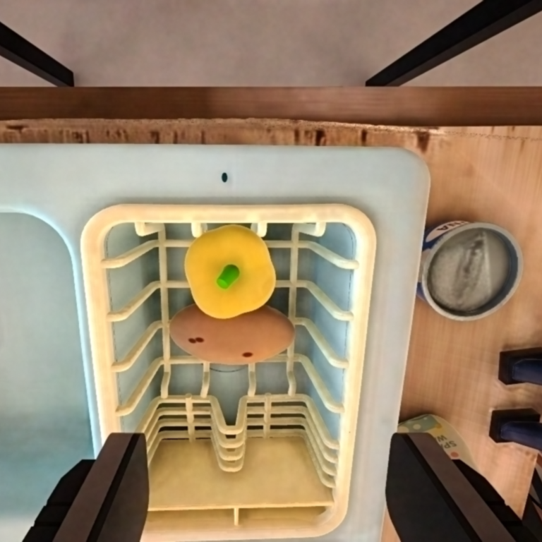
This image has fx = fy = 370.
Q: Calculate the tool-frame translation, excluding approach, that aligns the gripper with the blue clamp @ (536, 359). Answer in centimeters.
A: Shift 20.8cm right and 6.1cm down.
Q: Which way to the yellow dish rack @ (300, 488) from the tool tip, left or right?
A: Looks like right.
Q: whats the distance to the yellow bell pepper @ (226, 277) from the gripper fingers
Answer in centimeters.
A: The yellow bell pepper @ (226, 277) is 8.9cm away.
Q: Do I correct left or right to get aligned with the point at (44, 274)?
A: It's left for the point at (44, 274).
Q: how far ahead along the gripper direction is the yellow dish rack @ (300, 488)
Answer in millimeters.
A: 105mm forward.
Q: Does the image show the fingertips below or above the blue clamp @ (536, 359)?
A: The fingertips appear below the blue clamp @ (536, 359) in the image.
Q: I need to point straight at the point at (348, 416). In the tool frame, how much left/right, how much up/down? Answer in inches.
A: The alignment correction needed for the point at (348, 416) in the gripper's frame is 1.9in right and 2.0in down.
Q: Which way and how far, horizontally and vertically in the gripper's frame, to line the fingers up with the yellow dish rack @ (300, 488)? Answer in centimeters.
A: It's 2.8cm right and 10.4cm down in the gripper's frame.
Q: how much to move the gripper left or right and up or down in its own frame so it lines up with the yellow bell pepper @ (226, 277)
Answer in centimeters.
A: Move the gripper 1.2cm left and 2.3cm up.
